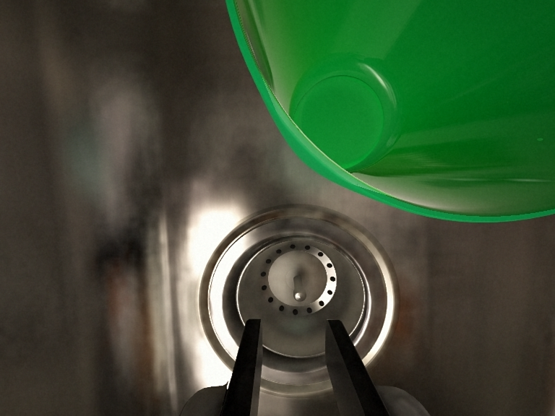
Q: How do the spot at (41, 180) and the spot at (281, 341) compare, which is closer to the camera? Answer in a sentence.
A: It looks like the spot at (41, 180) is nearer.
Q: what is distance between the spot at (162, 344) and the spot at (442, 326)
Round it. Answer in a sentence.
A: That's roughly 17 centimeters.
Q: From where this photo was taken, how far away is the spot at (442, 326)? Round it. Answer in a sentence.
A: Its depth is about 11 centimeters.
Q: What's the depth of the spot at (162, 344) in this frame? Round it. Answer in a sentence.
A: The spot at (162, 344) sits about 11 centimeters away.
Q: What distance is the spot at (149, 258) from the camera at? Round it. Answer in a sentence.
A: The depth is 11 centimeters.
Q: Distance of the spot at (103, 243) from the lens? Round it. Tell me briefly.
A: 9 centimeters from the camera.
